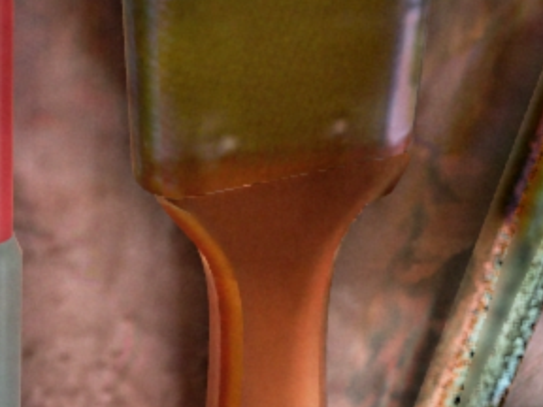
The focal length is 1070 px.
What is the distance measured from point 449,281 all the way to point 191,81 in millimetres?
71

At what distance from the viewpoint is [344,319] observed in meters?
0.159

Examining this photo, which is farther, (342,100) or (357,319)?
(357,319)

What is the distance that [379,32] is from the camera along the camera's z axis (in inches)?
4.48

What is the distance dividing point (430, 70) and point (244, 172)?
0.130 ft

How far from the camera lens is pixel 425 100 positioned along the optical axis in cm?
14.6

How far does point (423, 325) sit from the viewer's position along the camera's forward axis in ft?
0.547

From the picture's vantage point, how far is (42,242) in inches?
5.26

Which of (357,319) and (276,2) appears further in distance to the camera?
(357,319)

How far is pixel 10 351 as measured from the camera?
0.129 meters

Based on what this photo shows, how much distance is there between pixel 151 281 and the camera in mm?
143

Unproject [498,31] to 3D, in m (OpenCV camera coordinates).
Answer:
(0.031, -0.024, 0.146)

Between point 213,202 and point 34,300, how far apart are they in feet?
0.107

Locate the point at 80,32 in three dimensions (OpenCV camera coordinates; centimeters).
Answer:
(-2.2, -1.9, 12.3)

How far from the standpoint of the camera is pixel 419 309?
0.540 ft

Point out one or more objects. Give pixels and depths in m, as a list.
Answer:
- paint brush [281, 21]: 0.108 m
